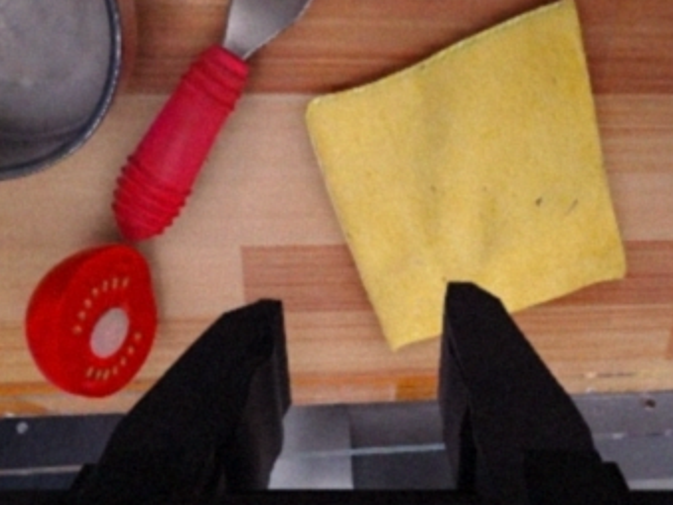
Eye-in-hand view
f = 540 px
What's the minimum gripper opening that fits around the red tomato? Give it in cm. Round it.
approximately 5 cm
From this vantage point, how far off is the yellow napkin? Give it in cm. Round it.
approximately 20 cm
What's the distance to the red tomato from the camera position? Give it in cm. Round it.
approximately 19 cm
Measure how far the red tomato at x=100, y=291 and the yellow napkin at x=445, y=144 are from each other. Give it in cm. Round it.
approximately 13 cm
